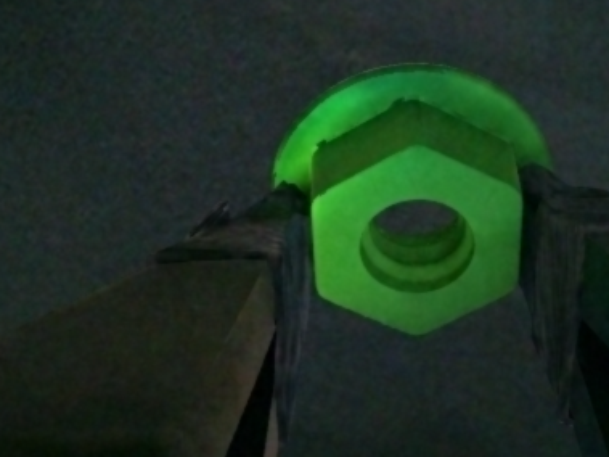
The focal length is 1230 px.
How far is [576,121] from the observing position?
207mm

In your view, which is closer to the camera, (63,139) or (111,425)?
(111,425)

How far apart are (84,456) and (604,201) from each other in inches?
2.86

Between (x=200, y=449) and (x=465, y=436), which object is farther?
(x=465, y=436)

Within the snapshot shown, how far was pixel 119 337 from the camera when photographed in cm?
9.8

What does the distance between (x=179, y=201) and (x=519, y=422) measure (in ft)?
0.274

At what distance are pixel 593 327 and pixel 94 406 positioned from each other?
0.186ft

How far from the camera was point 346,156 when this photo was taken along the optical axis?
0.140 metres

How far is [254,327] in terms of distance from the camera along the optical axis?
112 mm

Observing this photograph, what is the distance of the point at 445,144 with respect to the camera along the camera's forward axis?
0.136 meters

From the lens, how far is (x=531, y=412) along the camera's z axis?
244 millimetres

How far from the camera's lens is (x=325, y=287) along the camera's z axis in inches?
5.68

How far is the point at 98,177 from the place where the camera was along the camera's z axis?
0.214 m

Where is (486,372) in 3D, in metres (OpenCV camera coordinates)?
(0.035, 0.028, 0.238)

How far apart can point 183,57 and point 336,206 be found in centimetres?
7.2

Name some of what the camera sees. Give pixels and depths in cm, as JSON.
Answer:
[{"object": "green toy nut", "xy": [474, 171], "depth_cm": 13.5}]

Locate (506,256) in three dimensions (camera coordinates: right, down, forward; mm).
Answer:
(23, 3, 141)

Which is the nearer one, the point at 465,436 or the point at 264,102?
the point at 264,102
